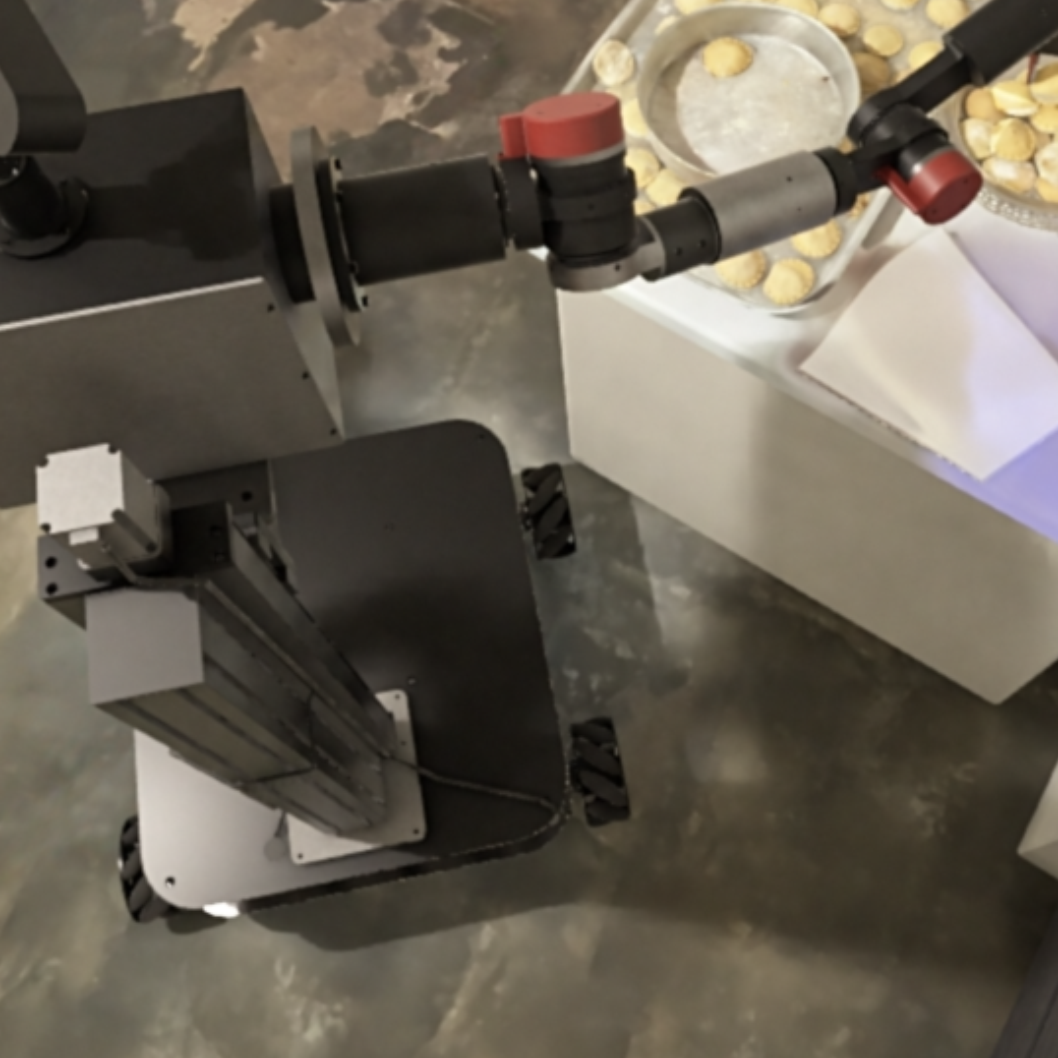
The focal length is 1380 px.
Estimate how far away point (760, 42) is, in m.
1.654
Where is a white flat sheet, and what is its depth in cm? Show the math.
Location: (881, 351)
Endpoints: (863, 289), (1009, 459)
Span in the image = √((1009 − 863)² + (459 − 289)²) = 224 px
Real span ≈ 24.1 cm
Distance = focal length × real span ÷ span in the image = 1380 × 24.1 ÷ 224 = 148.5 cm
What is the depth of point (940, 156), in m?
1.147
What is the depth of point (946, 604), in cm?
184.5
